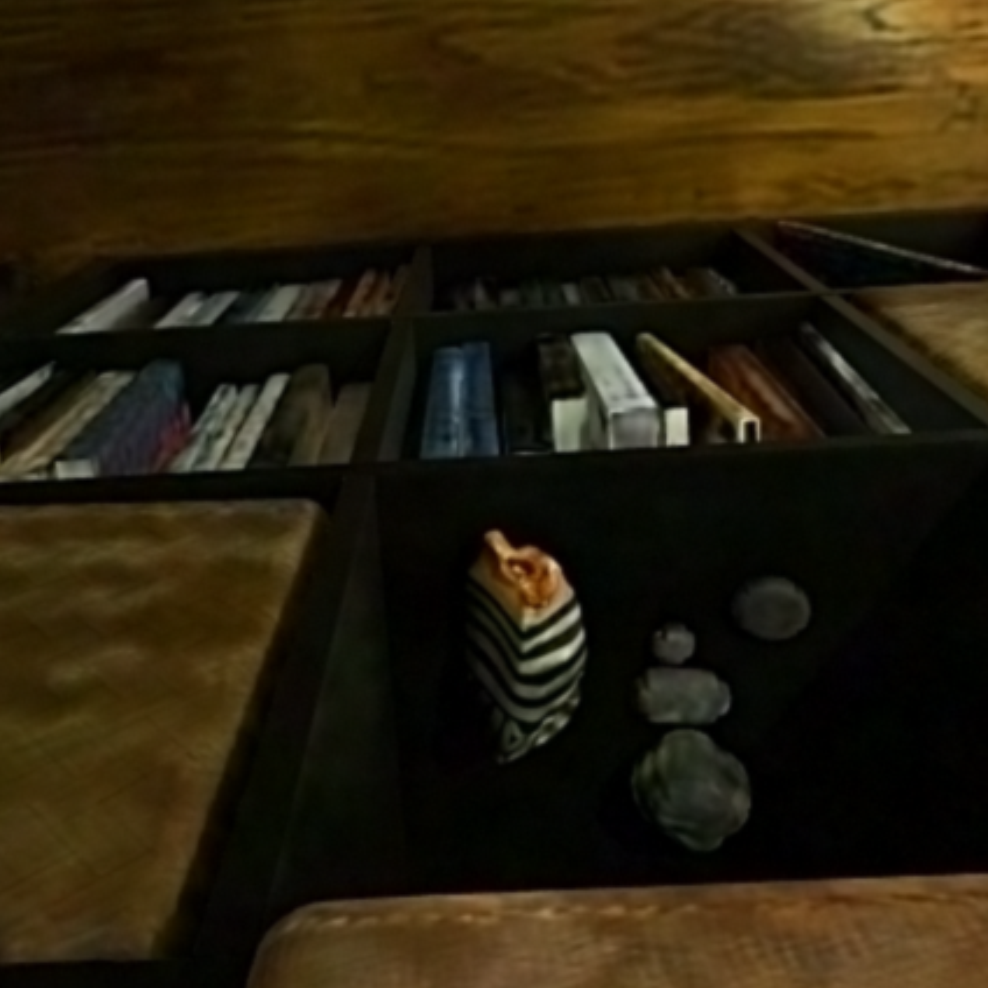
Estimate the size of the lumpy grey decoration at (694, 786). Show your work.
Real size: about 5.9 cm
Edge pixels: (655, 826), (729, 752)
Size in the image = sqrt((729 - 655)^2 + (826 - 752)^2) = 105 px
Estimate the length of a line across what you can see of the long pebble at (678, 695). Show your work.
Real size: about 5.3 cm
Edge pixels: (631, 692), (729, 699)
Size in the image = sqrt((729 - 631)^2 + (699 - 692)^2) = 98 px
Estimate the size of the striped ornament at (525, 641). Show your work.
Real size: about 10.5 cm
Edge pixels: (525, 545), (525, 752)
Size in the image = 752 - 545 = 207 px
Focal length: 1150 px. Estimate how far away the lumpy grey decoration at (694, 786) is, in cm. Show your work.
Distance from the camera = focal length * real size / size in the image = 1150 * 5.9 / 105 = 64.6 cm
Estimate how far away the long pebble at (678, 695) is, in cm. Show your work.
Distance from the camera = focal length * real size / size in the image = 1150 * 5.3 / 98 = 62.2 cm
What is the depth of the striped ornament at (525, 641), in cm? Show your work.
Distance from the camera = focal length * real size / size in the image = 1150 * 10.5 / 207 = 58.3 cm
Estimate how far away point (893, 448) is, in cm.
61.3
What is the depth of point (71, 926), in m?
0.316
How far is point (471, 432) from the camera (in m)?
0.751
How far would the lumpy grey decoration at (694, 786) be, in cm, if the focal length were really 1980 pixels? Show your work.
Distance from the camera = focal length * real size / size in the image = 1980 * 5.9 / 105 = 111.3 cm
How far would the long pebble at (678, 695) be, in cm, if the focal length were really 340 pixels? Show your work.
Distance from the camera = focal length * real size / size in the image = 340 * 5.3 / 98 = 18.4 cm
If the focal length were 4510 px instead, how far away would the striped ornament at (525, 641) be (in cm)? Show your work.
Distance from the camera = focal length * real size / size in the image = 4510 * 10.5 / 207 = 228.8 cm
